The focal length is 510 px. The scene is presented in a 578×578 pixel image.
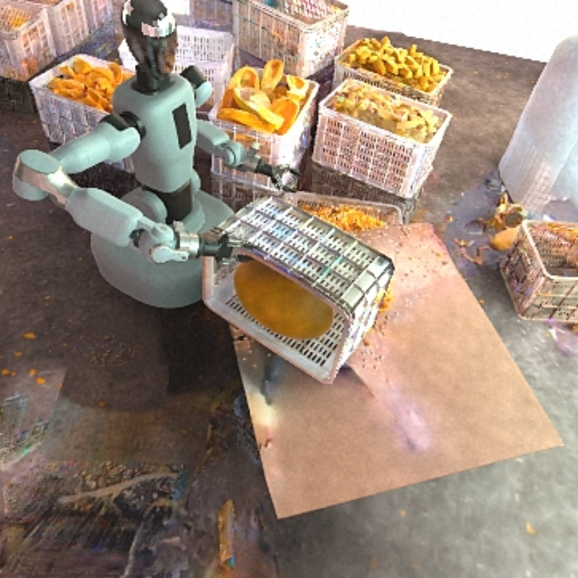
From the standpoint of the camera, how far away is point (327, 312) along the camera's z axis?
63.89 inches

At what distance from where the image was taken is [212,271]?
65.96 inches

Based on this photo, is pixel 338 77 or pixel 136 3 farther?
pixel 338 77

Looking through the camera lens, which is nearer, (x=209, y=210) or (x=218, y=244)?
(x=218, y=244)

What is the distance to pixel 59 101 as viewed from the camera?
2.159 m

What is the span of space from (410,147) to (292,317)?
3.292 ft

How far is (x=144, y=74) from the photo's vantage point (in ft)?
5.114

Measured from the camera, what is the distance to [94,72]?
2.257 metres

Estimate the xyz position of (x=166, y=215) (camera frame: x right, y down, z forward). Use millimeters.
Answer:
(-466, -278, 1922)

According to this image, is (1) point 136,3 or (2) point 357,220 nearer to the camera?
(1) point 136,3

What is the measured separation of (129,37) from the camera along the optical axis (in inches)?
57.71

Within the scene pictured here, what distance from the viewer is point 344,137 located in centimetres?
224.5

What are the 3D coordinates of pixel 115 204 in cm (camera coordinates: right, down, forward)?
(-44.8, -21.8, 130.4)

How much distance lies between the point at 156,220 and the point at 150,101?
47.0 cm

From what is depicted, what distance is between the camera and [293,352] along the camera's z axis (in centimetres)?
166.9

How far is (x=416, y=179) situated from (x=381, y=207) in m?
0.196

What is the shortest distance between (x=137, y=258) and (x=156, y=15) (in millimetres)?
892

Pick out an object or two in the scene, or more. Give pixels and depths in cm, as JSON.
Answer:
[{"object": "plastic basket", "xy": [351, 293], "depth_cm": 141.7}, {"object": "pulp crate", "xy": [394, 220], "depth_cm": 232.0}, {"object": "plastic crate", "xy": [298, 50], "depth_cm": 247.1}]
